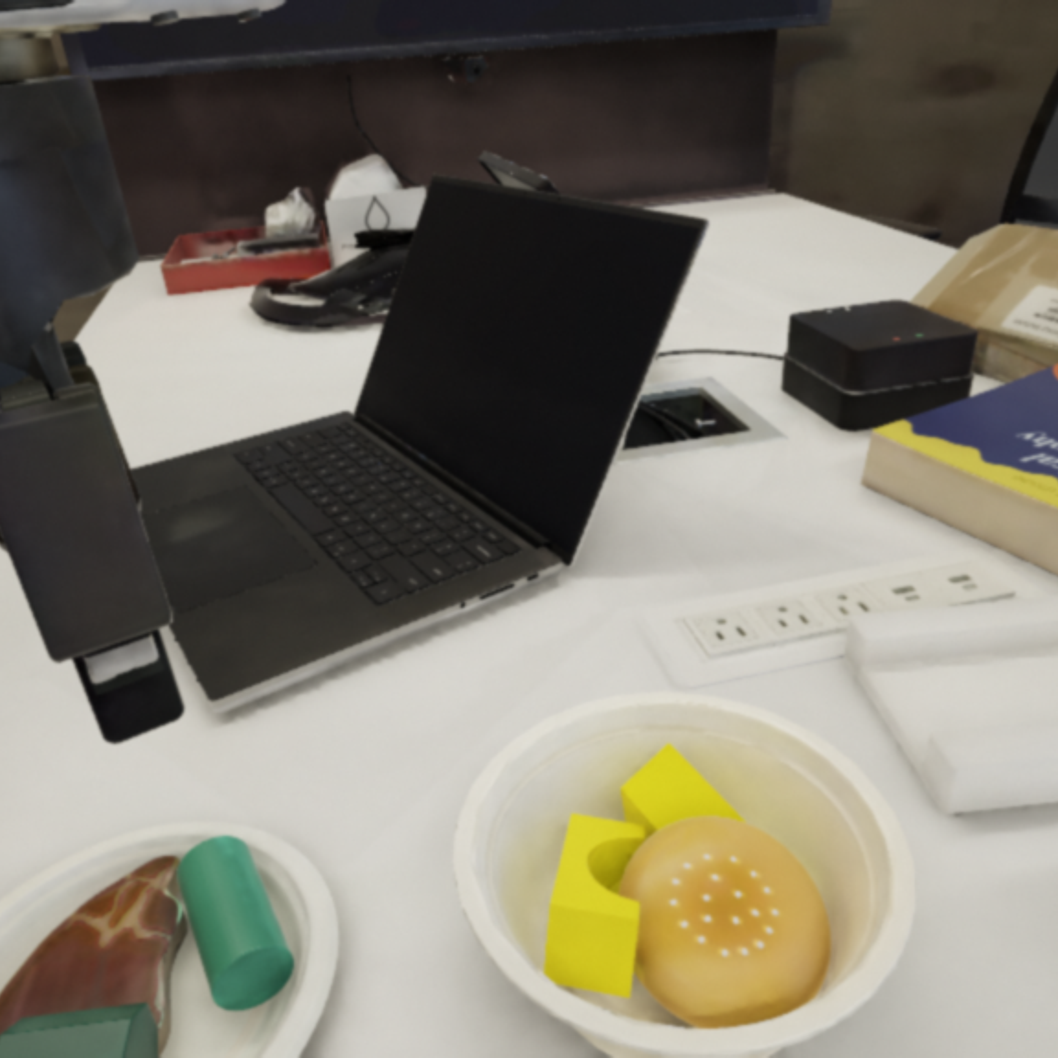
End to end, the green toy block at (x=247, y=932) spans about 0.066 m.
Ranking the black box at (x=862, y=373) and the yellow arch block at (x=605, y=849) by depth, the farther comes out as the black box.
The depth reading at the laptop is 0.622 m.
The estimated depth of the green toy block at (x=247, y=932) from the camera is 0.321 m.
